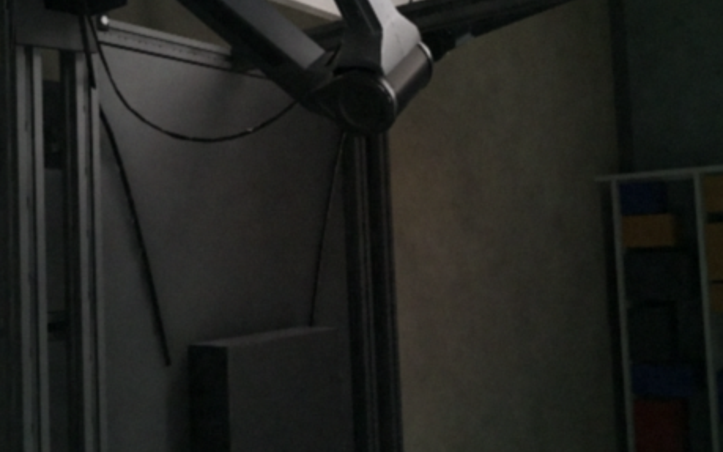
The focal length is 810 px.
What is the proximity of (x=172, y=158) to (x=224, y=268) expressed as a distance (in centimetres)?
16.6

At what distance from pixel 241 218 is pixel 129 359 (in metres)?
0.259

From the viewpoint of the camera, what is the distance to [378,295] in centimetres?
136.8

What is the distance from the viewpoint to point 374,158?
137.2cm

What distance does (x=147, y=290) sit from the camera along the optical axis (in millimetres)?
964

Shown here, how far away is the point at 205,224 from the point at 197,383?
7.96 inches

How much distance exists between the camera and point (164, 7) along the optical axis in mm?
1992

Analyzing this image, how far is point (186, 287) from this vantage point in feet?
3.337

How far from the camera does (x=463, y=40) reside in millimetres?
1222

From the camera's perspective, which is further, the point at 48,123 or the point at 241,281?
the point at 48,123

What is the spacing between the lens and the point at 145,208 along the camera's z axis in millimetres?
968

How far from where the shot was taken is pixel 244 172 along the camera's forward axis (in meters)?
1.117

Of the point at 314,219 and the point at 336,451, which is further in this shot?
the point at 314,219

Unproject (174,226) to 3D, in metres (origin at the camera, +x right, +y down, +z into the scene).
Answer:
(-0.234, 0.000, 1.005)

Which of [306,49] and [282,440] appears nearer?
[306,49]

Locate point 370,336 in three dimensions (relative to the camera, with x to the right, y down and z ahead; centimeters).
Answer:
(1.4, 17.6, 130.8)

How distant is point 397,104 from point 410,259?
220.2 centimetres

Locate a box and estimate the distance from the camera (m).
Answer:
(243, 424), 0.989 m
